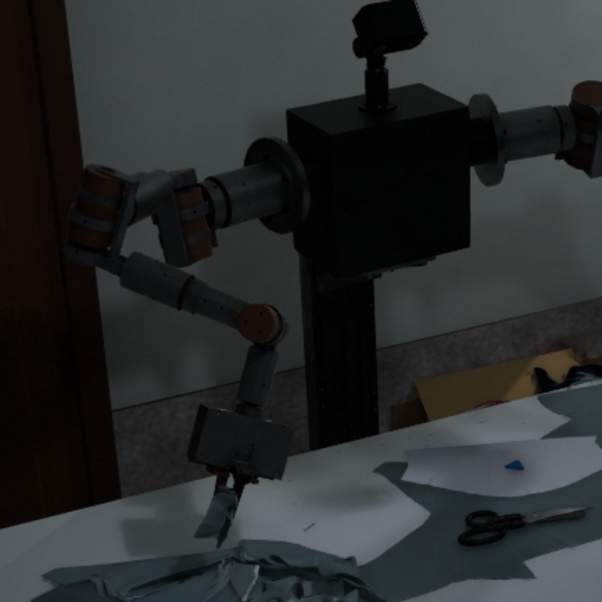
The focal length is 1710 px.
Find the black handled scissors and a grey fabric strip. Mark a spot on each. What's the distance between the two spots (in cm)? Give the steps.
Black handled scissors: at (531, 518), depth ≈ 276.3 cm
Grey fabric strip: at (215, 519), depth ≈ 255.3 cm
Difference across the image ≈ 49.8 cm
Depth difference = 276.3 - 255.3 = 21.0 cm
Straight-line distance = sqrt(difference across the image^2 + depth difference^2) = sqrt(49.8^2 + 21.0^2) = 54.0 cm
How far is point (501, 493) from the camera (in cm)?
285.3
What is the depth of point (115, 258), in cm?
259.2
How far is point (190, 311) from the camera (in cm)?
255.9
